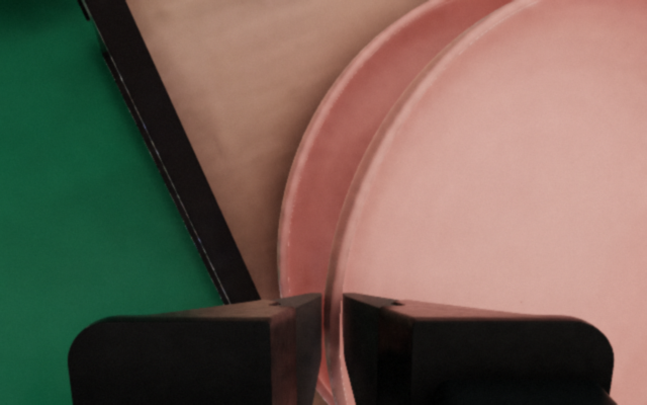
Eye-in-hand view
**Question:** Distance of the point at (623, 287) relative to the point at (181, 44)? In mm, please.
**Answer:** About 209 millimetres

**Question:** How far away does the point at (322, 185) sit from the point where this was shot? In mm, please.
**Answer:** About 192 millimetres

**Question:** how far away is the point at (623, 287) from the camera in this shot
In mm, please.
**Answer:** About 217 millimetres

